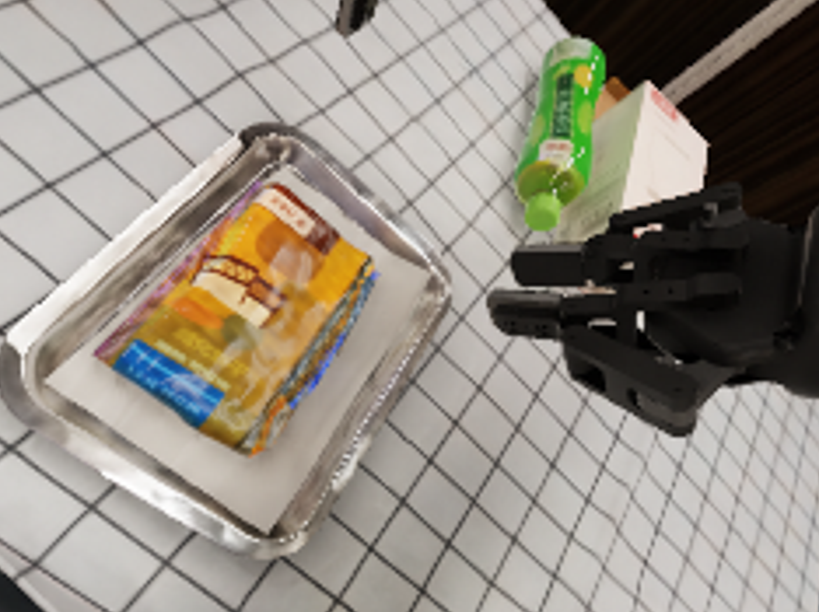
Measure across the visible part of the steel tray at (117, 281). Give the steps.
Actual size ~ 18.6 cm
Opposite edges: (112, 245), (384, 419)
Size in pixels = sqrt((384 - 112)**2 + (419 - 245)**2) = 323 px
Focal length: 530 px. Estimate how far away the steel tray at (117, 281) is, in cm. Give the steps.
Depth = focal length * actual size / size in pixels = 530 * 18.6 / 323 = 30.5 cm
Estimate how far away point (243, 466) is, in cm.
31.0
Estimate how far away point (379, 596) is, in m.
0.34
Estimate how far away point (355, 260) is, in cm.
36.3
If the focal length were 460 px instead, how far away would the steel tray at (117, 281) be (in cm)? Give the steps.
Depth = focal length * actual size / size in pixels = 460 * 18.6 / 323 = 26.5 cm
